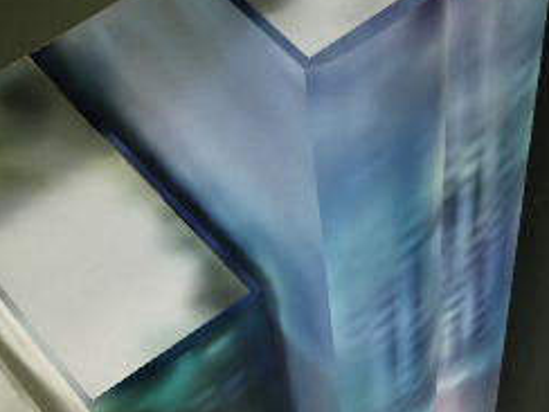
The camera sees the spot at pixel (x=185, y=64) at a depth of 17.5 cm.
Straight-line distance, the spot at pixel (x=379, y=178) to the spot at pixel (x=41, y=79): 8.4 cm.
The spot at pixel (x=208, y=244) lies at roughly 20.3 cm from the camera.
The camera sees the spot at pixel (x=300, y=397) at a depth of 23.4 cm.
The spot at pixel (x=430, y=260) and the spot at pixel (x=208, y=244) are 3.5 cm apart.
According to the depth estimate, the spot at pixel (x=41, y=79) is 22.8 cm from the camera.
